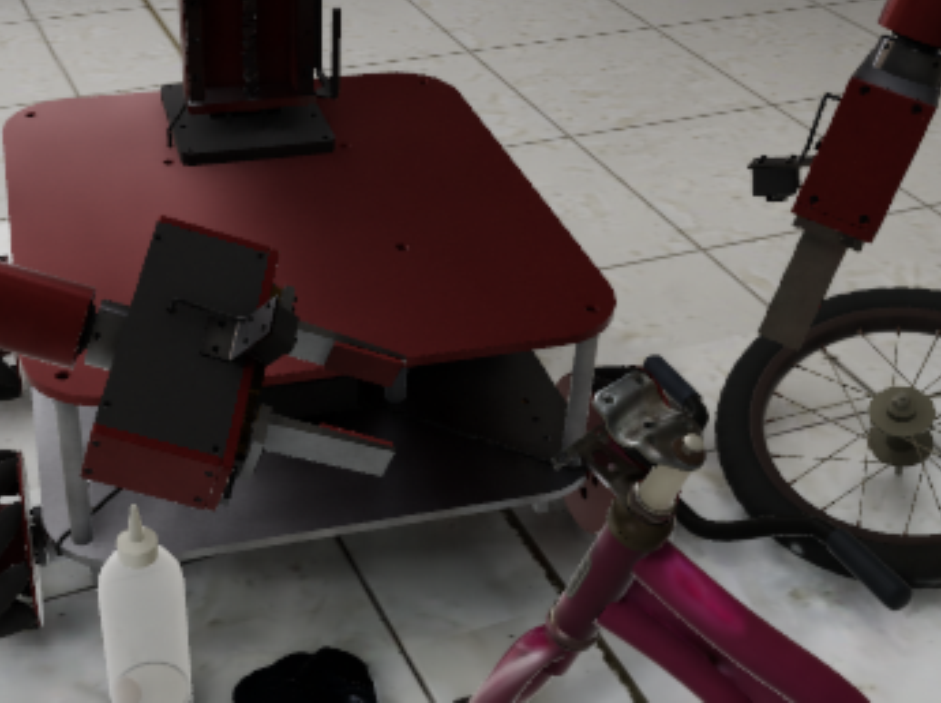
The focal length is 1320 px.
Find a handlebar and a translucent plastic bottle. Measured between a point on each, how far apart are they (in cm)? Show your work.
Handlebar: at (885, 589), depth ~ 127.7 cm
Translucent plastic bottle: at (159, 641), depth ~ 112.1 cm
Offset in the image plane ~ 67.7 cm
Depth offset = 127.7 - 112.1 = 15.6 cm
Distance = sqrt(offset in the image plane**2 + depth offset**2) = sqrt(67.7**2 + 15.6**2) = 69.5 cm
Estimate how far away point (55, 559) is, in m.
1.26
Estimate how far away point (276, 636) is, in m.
1.30
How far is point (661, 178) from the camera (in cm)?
215.1
